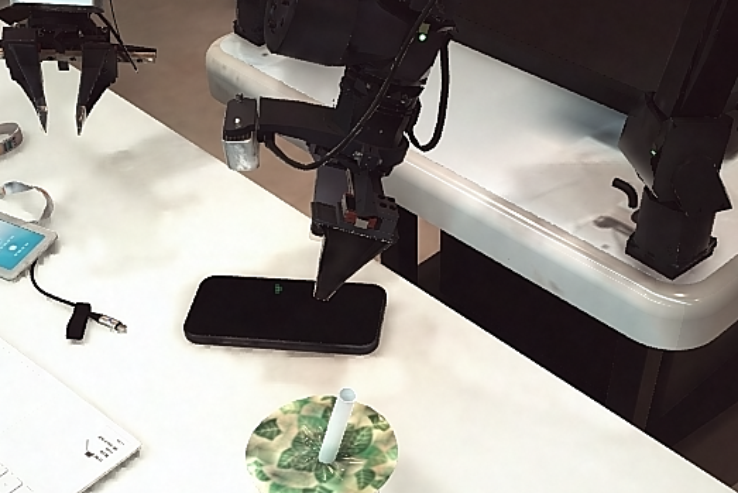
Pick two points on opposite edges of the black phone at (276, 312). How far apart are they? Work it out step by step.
True size ≈ 16.5 cm
Endpoints: (190, 307), (383, 320)
Size in the image = √((383 - 190)² + (320 - 307)²) = 193 px
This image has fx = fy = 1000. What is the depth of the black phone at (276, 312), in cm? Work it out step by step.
Depth = focal length × true size / size in the image = 1000 × 16.5 / 193 = 85.5 cm
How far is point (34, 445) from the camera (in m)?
0.750
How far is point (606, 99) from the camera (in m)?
1.056
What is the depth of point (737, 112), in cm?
103.9
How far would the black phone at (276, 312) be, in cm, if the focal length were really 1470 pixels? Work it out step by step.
Depth = focal length × true size / size in the image = 1470 × 16.5 / 193 = 125.7 cm
